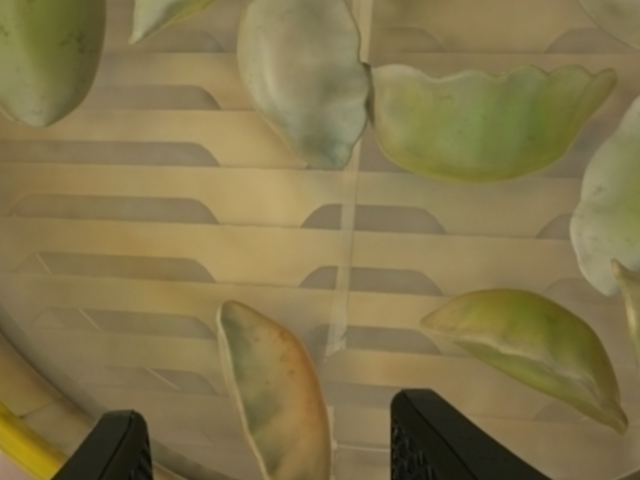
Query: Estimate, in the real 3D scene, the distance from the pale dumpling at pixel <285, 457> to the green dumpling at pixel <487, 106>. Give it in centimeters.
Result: about 8.2 centimeters
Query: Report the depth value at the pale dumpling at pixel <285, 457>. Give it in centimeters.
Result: about 17.0 centimeters
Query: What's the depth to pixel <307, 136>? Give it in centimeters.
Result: about 17.6 centimeters
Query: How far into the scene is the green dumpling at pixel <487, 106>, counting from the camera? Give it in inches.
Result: about 6.5 inches
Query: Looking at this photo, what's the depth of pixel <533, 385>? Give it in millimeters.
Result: about 175 millimeters
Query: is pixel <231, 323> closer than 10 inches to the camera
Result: yes
